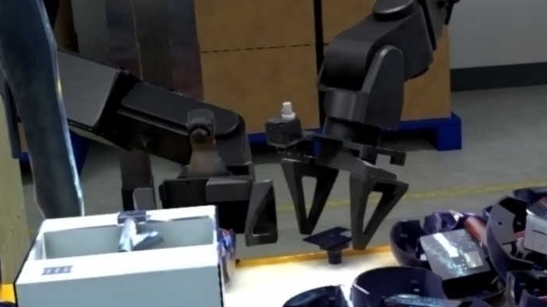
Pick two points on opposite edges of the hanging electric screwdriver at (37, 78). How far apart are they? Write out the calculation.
True span ≈ 4.1 cm
Endpoints: (3, 85), (58, 74)
Apparent span = √((58 - 3)² + (85 - 74)²) = 56 px
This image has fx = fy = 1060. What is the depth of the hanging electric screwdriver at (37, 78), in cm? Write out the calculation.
Depth = focal length · true span / apparent span = 1060 · 4.1 / 56 = 77.6 cm
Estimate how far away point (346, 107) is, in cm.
101.7
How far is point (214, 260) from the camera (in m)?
0.656
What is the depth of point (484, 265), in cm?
86.7
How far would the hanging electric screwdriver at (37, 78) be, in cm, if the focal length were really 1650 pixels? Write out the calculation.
Depth = focal length · true span / apparent span = 1650 · 4.1 / 56 = 120.8 cm
